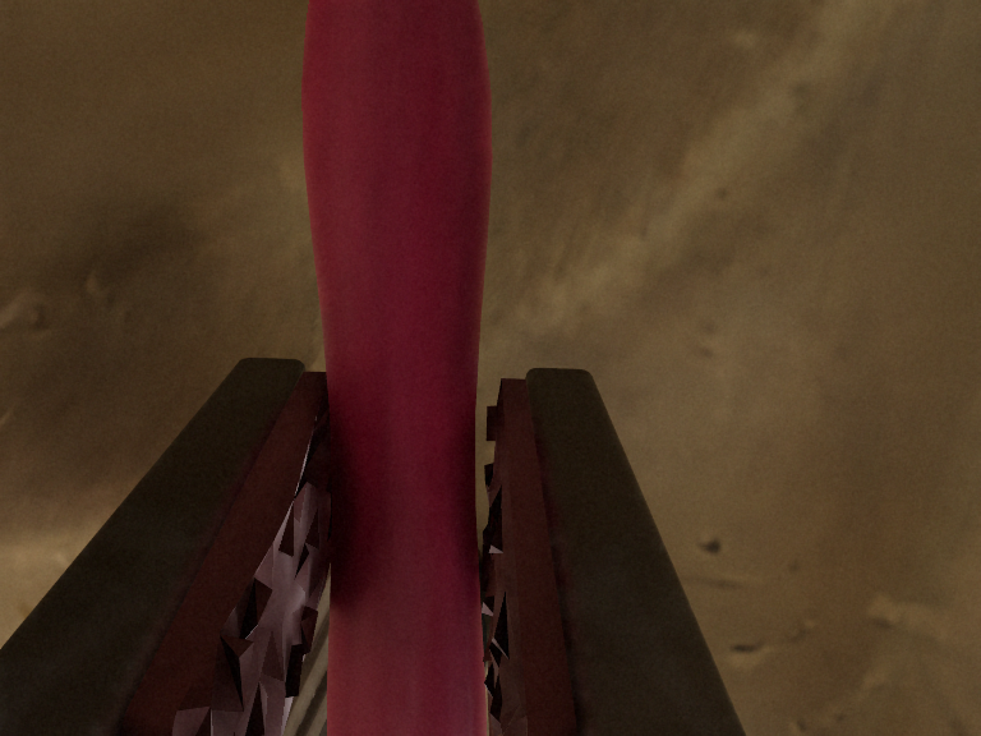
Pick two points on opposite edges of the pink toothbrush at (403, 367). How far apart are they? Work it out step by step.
Actual size ≈ 1.1 cm
Edges: (325, 369), (477, 366)
Apparent size = √((477 − 325)² + (369 − 366)²) = 152 px
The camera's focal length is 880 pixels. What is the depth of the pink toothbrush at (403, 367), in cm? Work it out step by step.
Depth = focal length × actual size / apparent size = 880 × 1.1 / 152 = 6.4 cm
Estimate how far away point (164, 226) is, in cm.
25.2
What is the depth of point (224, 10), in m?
0.279
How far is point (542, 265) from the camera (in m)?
0.144
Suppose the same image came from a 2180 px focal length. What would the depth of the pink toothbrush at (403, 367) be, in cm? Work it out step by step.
Depth = focal length × actual size / apparent size = 2180 × 1.1 / 152 = 15.8 cm
